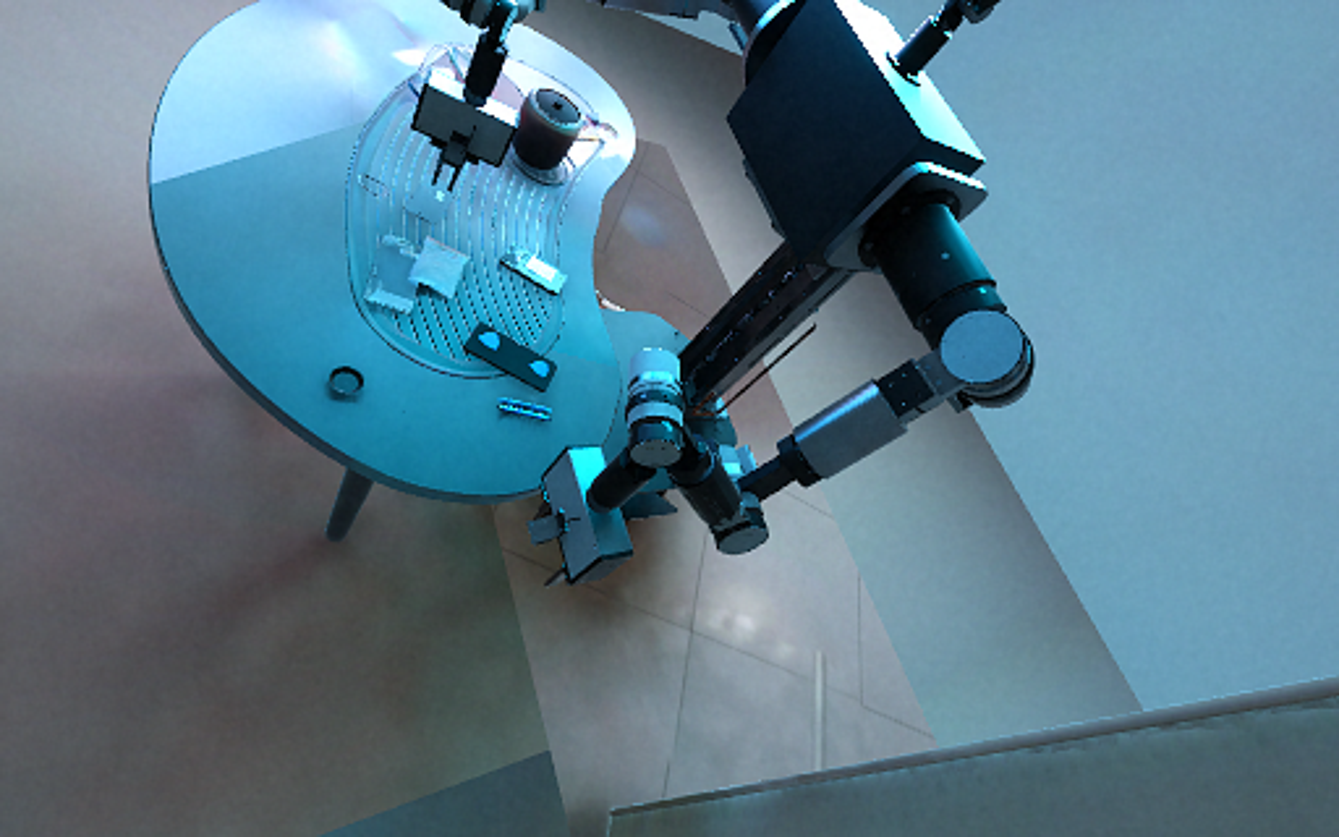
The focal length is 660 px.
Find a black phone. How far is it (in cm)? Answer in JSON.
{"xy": [508, 354], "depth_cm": 102.9}
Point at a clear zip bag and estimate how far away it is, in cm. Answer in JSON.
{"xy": [443, 275], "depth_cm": 104.1}
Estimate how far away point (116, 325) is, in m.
1.385
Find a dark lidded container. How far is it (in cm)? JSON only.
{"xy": [550, 134], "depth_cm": 123.4}
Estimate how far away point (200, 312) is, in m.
0.819
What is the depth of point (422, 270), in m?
1.021
